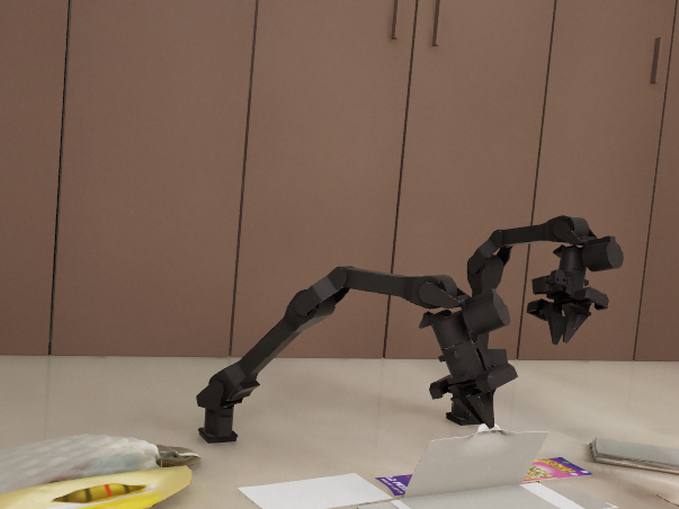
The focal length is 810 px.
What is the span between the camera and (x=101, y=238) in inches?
89.91

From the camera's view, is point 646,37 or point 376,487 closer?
point 376,487

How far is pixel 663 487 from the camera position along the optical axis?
157.5 cm

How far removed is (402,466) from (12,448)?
27.75 inches

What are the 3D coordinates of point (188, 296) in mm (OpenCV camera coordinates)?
(-436, 123, 2379)

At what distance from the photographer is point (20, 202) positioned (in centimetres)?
220.7

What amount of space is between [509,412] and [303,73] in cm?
114.5

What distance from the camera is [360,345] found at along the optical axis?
8.449ft

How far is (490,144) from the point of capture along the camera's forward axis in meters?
2.657

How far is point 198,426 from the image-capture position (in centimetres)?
173.6

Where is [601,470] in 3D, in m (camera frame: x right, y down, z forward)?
(0.541, 0.444, 1.650)

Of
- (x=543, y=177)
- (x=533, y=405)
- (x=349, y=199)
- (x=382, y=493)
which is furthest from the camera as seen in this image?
(x=543, y=177)

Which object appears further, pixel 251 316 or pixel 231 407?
pixel 251 316

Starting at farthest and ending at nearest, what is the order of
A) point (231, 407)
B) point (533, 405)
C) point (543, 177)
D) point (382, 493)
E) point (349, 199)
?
point (543, 177)
point (349, 199)
point (533, 405)
point (231, 407)
point (382, 493)

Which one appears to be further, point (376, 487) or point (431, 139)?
point (431, 139)

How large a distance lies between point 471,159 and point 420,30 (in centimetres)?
43.7

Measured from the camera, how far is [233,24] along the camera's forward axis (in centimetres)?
234.4

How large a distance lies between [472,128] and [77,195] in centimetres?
123.0

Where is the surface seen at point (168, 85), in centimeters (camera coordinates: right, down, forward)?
(-47.6, -47.3, 230.2)

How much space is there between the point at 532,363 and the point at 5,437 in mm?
1753

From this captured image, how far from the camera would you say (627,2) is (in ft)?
9.118

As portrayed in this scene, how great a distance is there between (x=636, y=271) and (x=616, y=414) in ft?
3.049

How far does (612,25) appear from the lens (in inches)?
108.94
